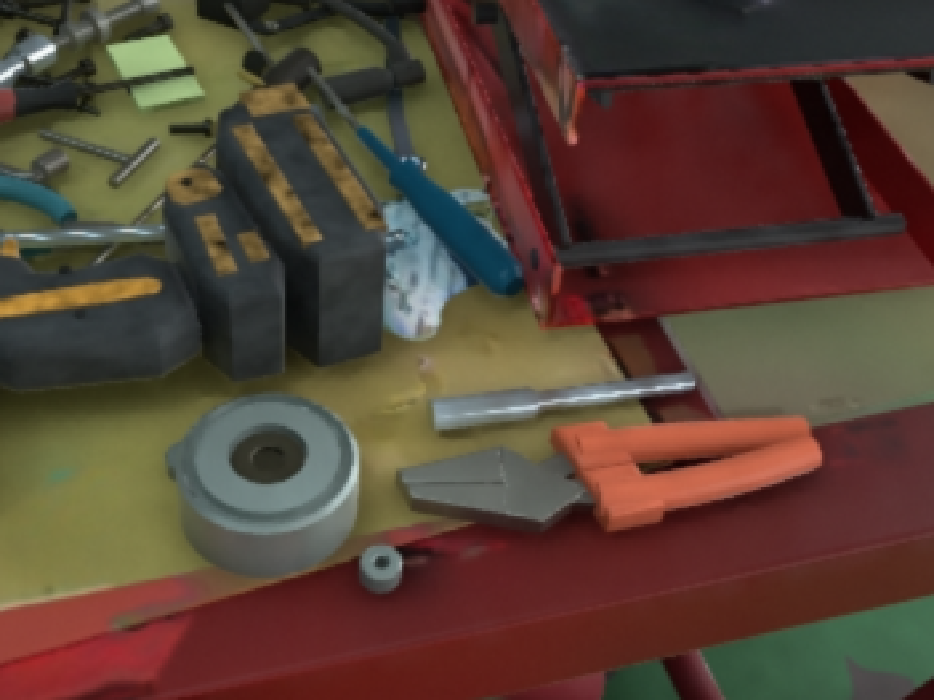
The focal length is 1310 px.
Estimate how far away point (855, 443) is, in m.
0.61
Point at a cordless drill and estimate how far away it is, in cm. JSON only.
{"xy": [294, 251], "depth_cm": 57.4}
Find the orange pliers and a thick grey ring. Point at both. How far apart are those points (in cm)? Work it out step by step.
Orange pliers: at (610, 472), depth ≈ 56.0 cm
Thick grey ring: at (280, 451), depth ≈ 53.7 cm
Gap in the image plane ≈ 13.8 cm
Depth gap = 56.0 − 53.7 = 2.3 cm
Straight-line distance = √(gap in the image plane² + depth gap²) = √(13.8² + 2.3²) = 14.0 cm
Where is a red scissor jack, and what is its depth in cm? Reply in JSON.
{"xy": [725, 184], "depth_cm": 73.5}
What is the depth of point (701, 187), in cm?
73.2
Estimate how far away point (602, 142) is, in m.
0.76
